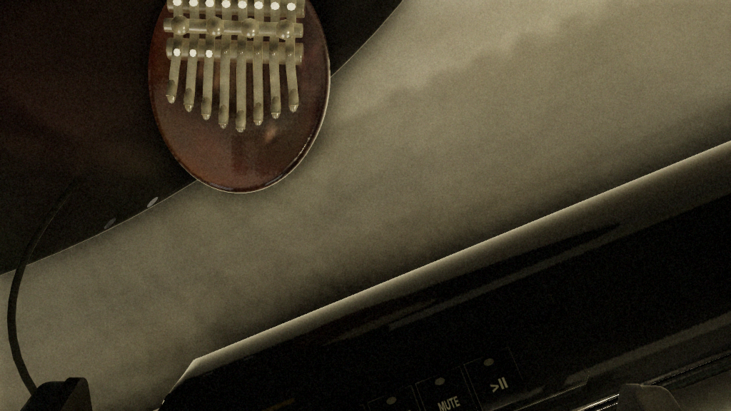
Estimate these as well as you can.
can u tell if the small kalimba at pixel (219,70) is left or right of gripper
Easy: left.
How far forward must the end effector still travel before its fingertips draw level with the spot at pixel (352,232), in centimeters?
The spot at pixel (352,232) is 12cm ahead.
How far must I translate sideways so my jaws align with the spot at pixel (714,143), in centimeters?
12cm right.
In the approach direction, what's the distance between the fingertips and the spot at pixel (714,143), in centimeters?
13cm from the fingertips.
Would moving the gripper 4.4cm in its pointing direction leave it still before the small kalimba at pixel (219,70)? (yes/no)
yes
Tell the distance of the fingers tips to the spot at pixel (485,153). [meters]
Around 0.13m to the spot at pixel (485,153).
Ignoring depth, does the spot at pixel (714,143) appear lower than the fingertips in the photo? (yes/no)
No.
